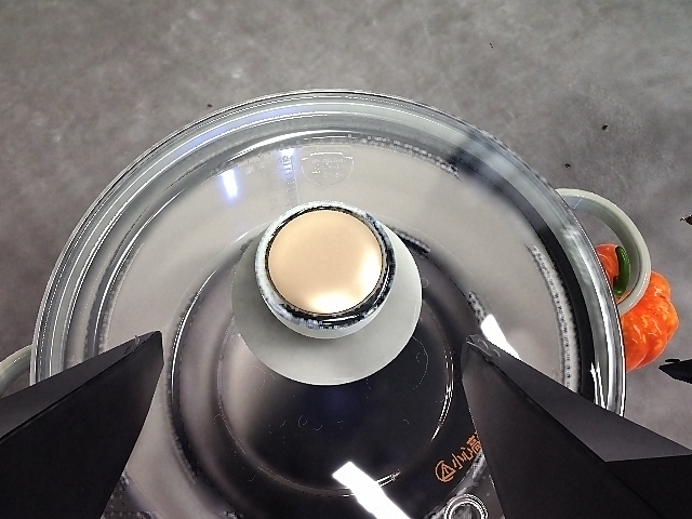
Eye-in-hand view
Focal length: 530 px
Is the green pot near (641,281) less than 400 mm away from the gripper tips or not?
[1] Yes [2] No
[1]
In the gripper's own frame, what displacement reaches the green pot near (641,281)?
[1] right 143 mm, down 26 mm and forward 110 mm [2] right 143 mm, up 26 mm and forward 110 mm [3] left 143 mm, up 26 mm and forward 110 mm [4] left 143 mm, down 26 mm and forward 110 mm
[1]
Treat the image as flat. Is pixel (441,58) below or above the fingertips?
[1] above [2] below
[1]
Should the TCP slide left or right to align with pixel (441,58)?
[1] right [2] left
[1]
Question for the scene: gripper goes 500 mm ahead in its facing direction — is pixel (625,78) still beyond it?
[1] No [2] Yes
[1]
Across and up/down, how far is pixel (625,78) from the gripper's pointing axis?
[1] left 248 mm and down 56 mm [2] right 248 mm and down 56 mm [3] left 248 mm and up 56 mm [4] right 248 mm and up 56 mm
[4]
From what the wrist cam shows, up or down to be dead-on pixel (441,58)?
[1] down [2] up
[2]
